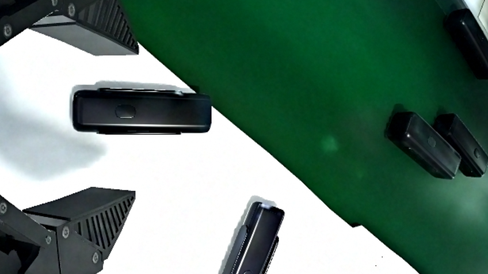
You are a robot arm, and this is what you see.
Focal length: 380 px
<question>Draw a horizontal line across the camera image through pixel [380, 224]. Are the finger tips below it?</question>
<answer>no</answer>
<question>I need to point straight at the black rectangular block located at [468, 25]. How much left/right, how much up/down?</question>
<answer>right: 30.7 cm, up: 11.1 cm</answer>
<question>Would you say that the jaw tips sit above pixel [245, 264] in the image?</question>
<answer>yes</answer>
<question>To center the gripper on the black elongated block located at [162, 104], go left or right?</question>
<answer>right</answer>
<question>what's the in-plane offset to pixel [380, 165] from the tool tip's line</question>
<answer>right: 18.7 cm, down: 4.1 cm</answer>
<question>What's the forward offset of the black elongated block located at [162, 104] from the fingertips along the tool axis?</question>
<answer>4.1 cm</answer>
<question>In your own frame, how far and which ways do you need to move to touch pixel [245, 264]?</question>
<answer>right: 6.3 cm, down: 10.4 cm, forward: 6.9 cm</answer>
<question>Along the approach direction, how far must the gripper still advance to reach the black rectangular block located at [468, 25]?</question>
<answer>19.4 cm</answer>
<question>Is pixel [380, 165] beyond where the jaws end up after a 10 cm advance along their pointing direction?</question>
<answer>yes</answer>
